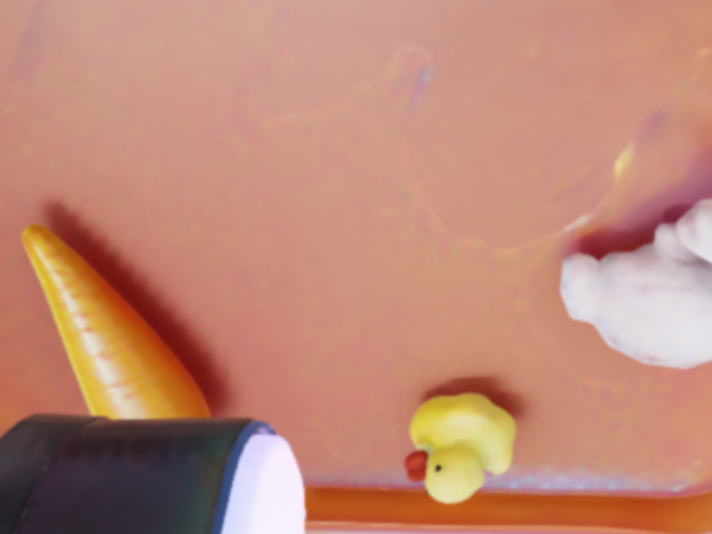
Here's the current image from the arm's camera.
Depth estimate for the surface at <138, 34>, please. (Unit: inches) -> About 8.3 inches.
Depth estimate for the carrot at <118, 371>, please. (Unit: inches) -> About 10.4 inches.
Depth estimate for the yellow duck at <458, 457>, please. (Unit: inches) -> About 10.7 inches.
